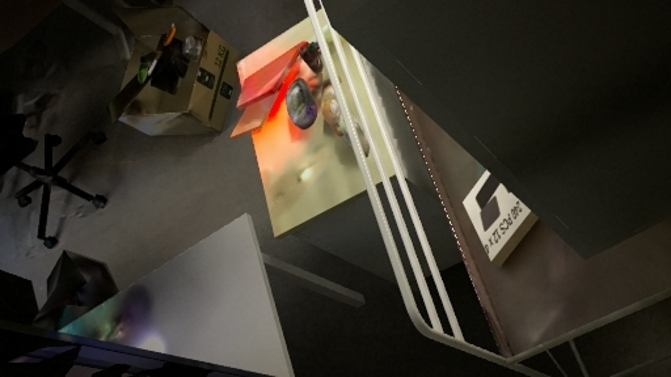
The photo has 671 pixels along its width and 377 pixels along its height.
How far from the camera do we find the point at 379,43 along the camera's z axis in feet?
2.055

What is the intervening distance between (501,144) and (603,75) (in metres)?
0.126

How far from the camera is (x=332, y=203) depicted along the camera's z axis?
2.065 meters

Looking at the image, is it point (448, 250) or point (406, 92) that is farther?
point (448, 250)

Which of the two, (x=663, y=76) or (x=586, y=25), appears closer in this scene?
(x=586, y=25)

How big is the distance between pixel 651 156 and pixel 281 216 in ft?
4.326

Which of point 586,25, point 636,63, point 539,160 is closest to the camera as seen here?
point 586,25

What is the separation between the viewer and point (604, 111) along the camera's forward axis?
0.827m

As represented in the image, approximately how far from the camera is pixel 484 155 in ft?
2.720

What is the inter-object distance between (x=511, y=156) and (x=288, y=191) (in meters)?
1.352

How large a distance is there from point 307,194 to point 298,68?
1.381 ft

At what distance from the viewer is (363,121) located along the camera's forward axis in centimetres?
160.4

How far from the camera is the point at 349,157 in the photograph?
6.841 ft

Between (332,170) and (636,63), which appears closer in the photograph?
(636,63)

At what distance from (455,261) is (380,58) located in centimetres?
208.5

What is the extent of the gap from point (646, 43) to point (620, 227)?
448 millimetres

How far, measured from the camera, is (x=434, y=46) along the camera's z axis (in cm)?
65.0

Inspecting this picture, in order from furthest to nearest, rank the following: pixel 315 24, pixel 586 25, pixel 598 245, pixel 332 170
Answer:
pixel 332 170
pixel 315 24
pixel 598 245
pixel 586 25

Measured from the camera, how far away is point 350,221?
220.8cm

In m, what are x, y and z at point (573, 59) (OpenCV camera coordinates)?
(0.229, -0.124, 0.727)

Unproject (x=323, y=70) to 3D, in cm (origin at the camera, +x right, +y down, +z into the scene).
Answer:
(-3.7, -35.2, 224.2)

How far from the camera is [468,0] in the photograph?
0.614m

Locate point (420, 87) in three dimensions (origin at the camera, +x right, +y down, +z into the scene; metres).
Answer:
(0.077, -0.093, 0.692)
